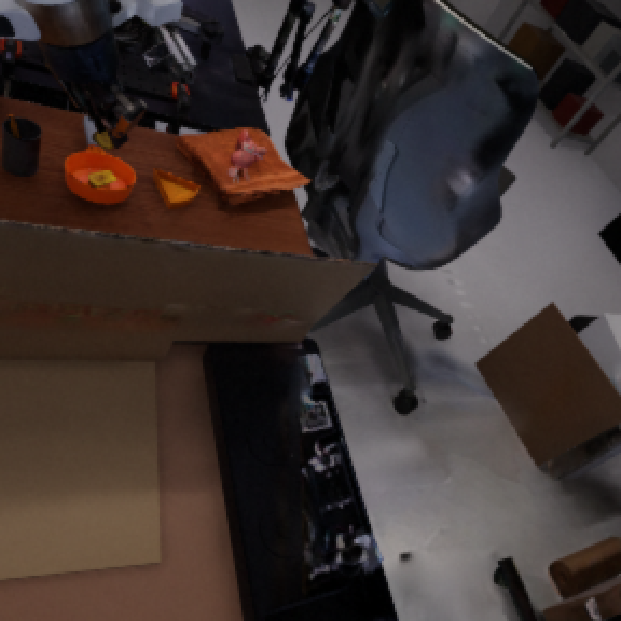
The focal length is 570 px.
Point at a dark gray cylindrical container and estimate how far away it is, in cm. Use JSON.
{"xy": [22, 149], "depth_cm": 71.4}
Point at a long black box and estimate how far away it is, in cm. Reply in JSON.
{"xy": [277, 490], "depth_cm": 72.0}
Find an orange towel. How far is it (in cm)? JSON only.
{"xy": [212, 169], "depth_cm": 88.9}
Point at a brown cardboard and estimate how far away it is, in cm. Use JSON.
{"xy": [59, 324], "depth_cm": 68.7}
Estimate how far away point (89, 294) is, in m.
0.638
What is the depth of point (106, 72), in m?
0.607
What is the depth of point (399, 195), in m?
1.333
